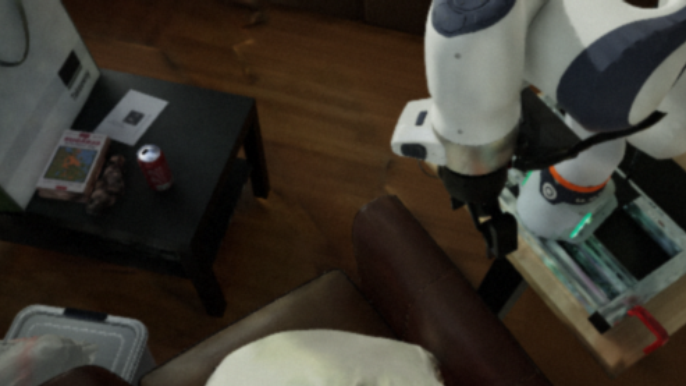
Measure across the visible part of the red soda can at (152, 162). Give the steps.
Real size ≈ 12.4 cm
Edges: (145, 146), (165, 189)
Size in pixels = √((165 − 145)² + (189 − 146)²) = 47 px
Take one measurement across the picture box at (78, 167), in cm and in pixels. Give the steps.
Real size ≈ 13.1 cm
Edges: (51, 156), (97, 175)
Size in pixels = √((97 − 51)² + (175 − 156)²) = 50 px
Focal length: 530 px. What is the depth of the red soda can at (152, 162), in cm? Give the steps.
Depth = focal length × real size ÷ size in pixels = 530 × 12.4 ÷ 47 = 139.8 cm
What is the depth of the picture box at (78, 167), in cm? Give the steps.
Depth = focal length × real size ÷ size in pixels = 530 × 13.1 ÷ 50 = 138.9 cm
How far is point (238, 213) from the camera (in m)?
1.97
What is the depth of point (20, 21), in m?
1.29
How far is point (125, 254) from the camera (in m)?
1.63
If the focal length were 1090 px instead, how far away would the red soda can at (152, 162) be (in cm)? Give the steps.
Depth = focal length × real size ÷ size in pixels = 1090 × 12.4 ÷ 47 = 287.6 cm
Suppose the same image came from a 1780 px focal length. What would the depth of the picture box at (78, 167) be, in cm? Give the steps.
Depth = focal length × real size ÷ size in pixels = 1780 × 13.1 ÷ 50 = 466.4 cm
